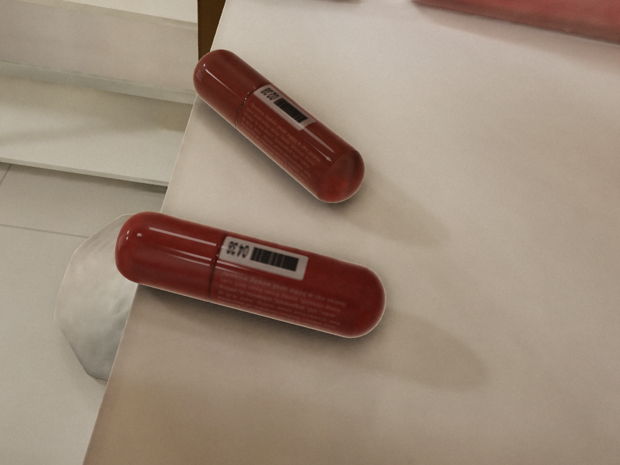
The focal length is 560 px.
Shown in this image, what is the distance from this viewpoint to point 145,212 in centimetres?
16.3

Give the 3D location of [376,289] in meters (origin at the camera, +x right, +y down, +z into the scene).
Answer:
(0.019, 0.016, 0.157)

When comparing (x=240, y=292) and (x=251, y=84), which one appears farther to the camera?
(x=251, y=84)

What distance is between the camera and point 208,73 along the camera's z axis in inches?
8.14

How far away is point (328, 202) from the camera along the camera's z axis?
19.6 cm

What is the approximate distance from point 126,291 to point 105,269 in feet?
0.28

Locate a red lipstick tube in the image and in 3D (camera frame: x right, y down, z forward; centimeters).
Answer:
(245, 103), at (-2.3, -4.6, 19.9)

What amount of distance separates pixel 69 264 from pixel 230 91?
112.4 centimetres

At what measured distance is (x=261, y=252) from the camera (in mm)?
157

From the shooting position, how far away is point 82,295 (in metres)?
1.12

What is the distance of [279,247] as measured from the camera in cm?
16.1

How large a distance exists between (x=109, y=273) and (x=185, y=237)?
3.419 feet

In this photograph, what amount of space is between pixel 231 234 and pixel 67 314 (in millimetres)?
1075

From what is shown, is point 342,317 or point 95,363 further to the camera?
point 95,363

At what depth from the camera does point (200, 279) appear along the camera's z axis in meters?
0.15

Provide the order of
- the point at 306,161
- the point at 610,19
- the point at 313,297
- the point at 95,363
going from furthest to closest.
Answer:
the point at 95,363 → the point at 610,19 → the point at 306,161 → the point at 313,297

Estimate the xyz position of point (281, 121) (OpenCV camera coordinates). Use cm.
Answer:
(-1.0, -3.8, 19.4)

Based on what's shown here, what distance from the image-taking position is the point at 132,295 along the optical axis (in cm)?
108.7
